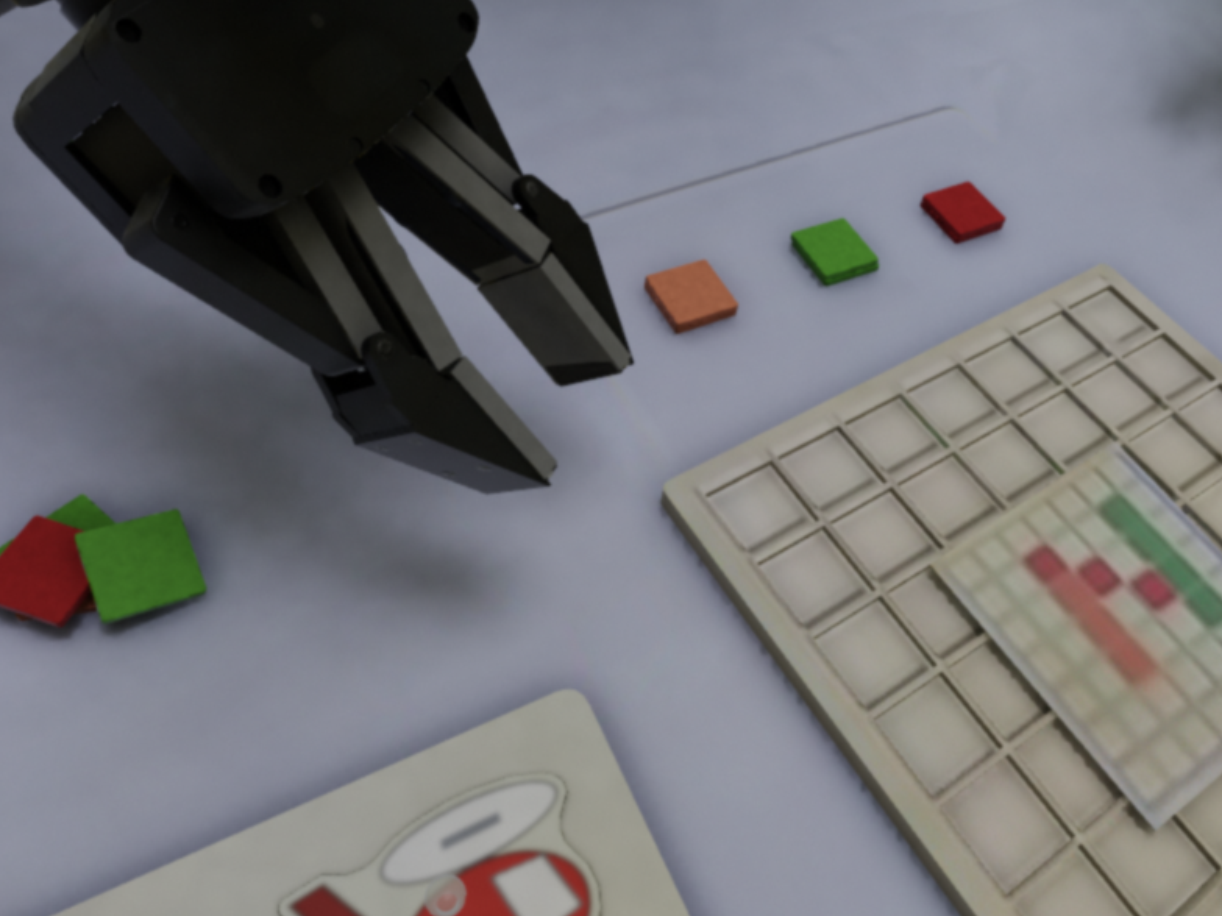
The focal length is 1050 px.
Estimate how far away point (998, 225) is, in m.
0.439
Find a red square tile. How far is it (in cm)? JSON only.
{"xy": [965, 197], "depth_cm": 44.3}
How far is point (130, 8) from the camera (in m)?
0.187
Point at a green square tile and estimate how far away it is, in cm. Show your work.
Position in the image: (120, 570)
Edges: (127, 521), (154, 610)
Size in the image = sqrt((154 - 127)^2 + (610 - 521)^2) = 93 px
Actual size: about 2.6 cm
Distance = focal length * actual size / size in the image = 1050 * 2.6 / 93 = 29.4 cm
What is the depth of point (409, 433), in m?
0.236
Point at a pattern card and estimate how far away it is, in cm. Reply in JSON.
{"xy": [1149, 665], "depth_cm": 31.2}
